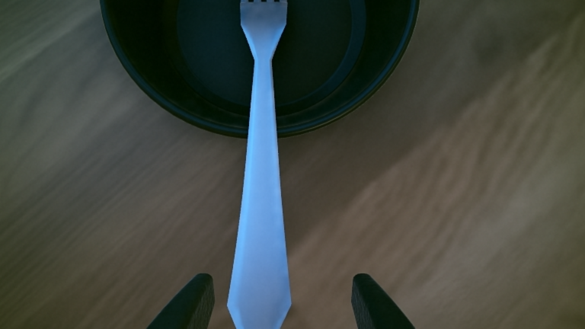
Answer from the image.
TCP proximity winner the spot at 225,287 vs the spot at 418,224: the spot at 225,287
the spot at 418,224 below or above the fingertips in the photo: above
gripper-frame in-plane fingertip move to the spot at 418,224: 62 mm to the right, 26 mm down
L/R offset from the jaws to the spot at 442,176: 74 mm to the right
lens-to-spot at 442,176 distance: 221 mm
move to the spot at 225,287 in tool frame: 28 mm to the left, 49 mm down, 54 mm forward
